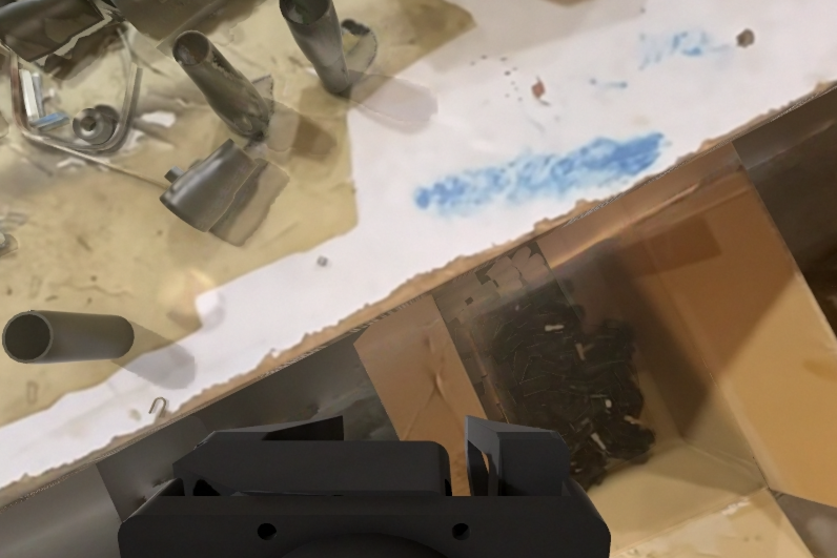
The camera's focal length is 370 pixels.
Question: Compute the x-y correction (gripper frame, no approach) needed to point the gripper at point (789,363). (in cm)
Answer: right 38.6 cm, down 3.0 cm

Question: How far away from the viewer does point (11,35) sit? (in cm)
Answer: 18.9 cm

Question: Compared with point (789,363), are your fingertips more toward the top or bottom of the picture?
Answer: bottom

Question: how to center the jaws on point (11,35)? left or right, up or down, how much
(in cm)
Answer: left 20.1 cm, up 19.4 cm

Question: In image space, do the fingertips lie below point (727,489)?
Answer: no

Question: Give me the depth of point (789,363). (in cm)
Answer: 38.7 cm

